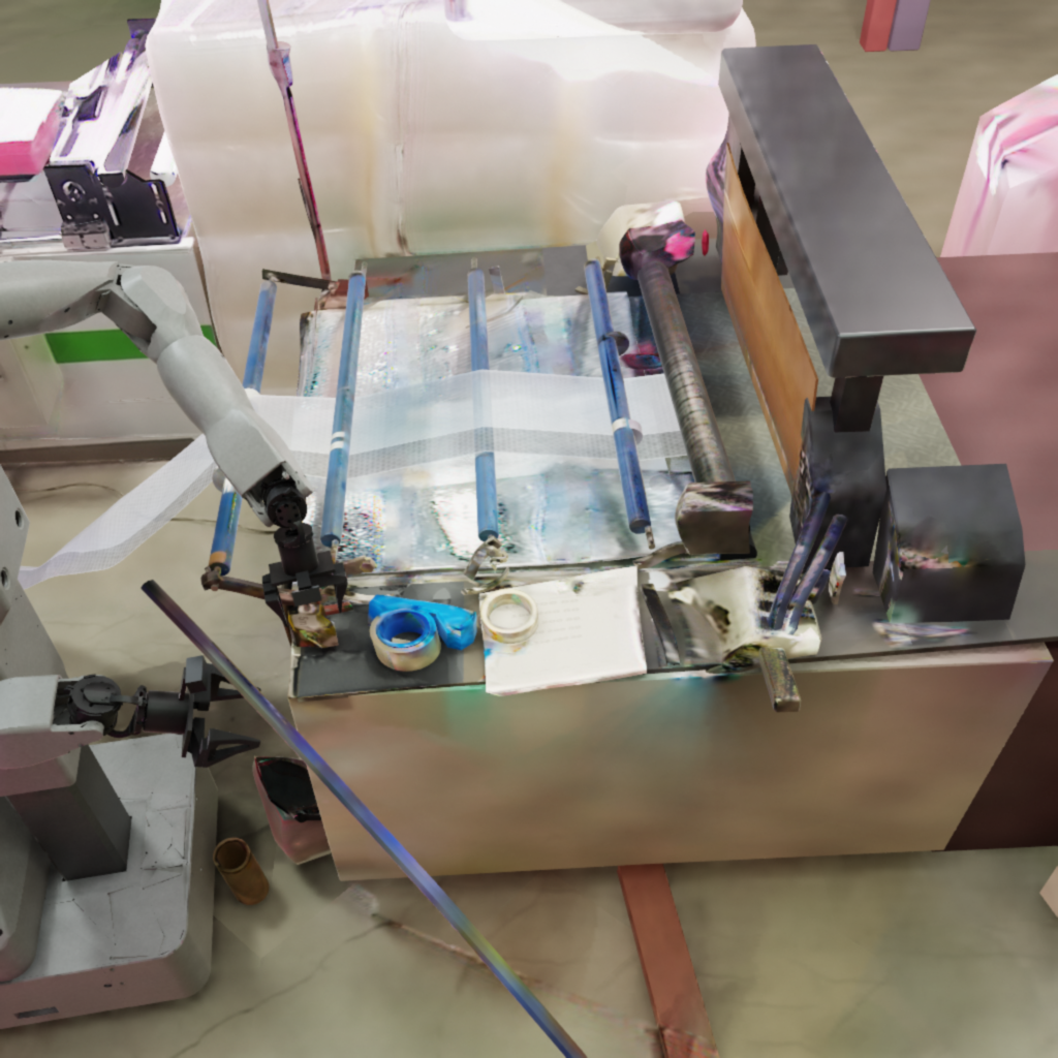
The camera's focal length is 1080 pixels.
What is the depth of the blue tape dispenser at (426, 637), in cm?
179.6
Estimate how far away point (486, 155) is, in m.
2.697
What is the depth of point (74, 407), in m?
3.165
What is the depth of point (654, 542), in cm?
185.4
